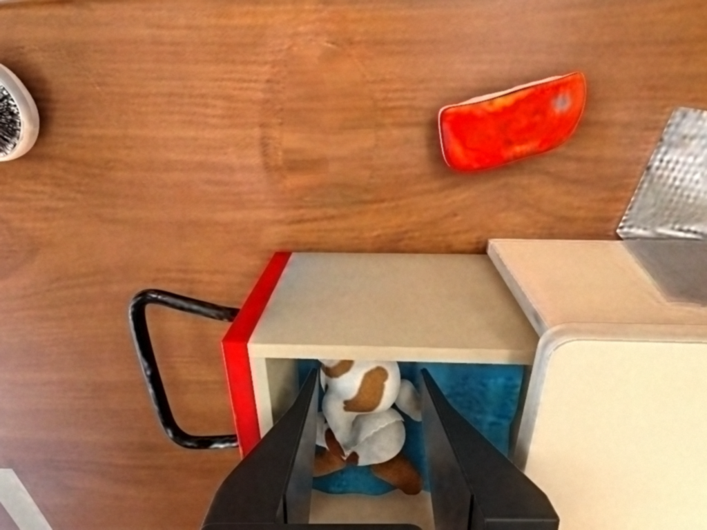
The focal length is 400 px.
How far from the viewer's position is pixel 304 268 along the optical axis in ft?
0.658

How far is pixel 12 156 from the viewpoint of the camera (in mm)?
192

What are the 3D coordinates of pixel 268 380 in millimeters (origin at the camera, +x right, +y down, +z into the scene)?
(-32, 43, 149)

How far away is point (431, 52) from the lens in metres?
0.178

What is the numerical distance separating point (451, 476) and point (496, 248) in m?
0.109

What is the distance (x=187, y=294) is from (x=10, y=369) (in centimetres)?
14.7

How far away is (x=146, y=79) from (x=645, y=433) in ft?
0.811

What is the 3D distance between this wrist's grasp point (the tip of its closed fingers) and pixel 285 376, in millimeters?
38

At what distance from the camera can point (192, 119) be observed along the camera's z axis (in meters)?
0.196

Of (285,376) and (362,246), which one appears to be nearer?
(285,376)

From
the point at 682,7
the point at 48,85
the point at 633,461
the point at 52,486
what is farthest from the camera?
the point at 52,486

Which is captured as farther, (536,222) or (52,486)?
(52,486)

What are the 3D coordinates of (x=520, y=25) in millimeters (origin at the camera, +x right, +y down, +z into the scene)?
(72, -104, 172)

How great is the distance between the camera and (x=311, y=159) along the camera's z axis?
0.200 meters

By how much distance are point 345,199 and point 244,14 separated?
94 millimetres

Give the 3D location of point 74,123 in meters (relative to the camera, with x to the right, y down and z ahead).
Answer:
(-0.141, -0.071, 0.200)

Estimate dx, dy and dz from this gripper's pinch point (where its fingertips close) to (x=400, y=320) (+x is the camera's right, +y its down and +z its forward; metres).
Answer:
(0.011, -0.031, -0.028)

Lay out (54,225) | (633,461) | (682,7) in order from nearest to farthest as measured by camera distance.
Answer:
(633,461)
(682,7)
(54,225)

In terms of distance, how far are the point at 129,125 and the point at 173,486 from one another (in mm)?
265

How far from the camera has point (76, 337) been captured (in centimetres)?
25.4

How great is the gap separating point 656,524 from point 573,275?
0.095m

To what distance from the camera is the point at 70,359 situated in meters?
0.262

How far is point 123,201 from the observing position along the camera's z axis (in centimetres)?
21.5

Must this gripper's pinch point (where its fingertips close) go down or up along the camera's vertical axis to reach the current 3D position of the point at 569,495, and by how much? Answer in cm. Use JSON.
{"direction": "down", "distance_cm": 2.9}

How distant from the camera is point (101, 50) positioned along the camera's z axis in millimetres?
186

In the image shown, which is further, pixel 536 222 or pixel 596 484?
pixel 536 222

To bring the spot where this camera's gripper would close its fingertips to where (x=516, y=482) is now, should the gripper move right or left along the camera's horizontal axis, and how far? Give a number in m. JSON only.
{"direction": "right", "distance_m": 0.041}
